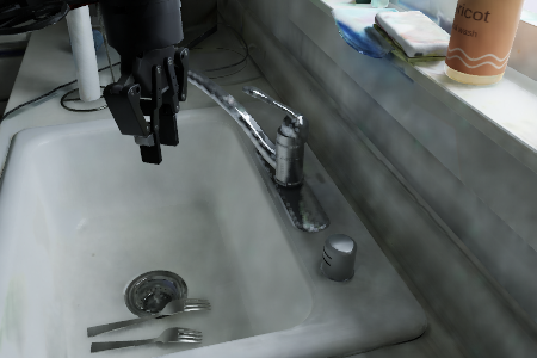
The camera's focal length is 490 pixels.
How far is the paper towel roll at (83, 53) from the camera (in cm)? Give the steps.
Real size ≈ 4.8 cm
Edges: (72, 55), (95, 52)
Size in pixels = √((95 − 72)² + (55 − 52)²) = 23 px
Depth = focal length × real size ÷ size in pixels = 490 × 4.8 ÷ 23 = 102.3 cm
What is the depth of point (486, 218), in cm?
53.8
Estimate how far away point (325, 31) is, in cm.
86.4
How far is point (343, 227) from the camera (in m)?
0.72
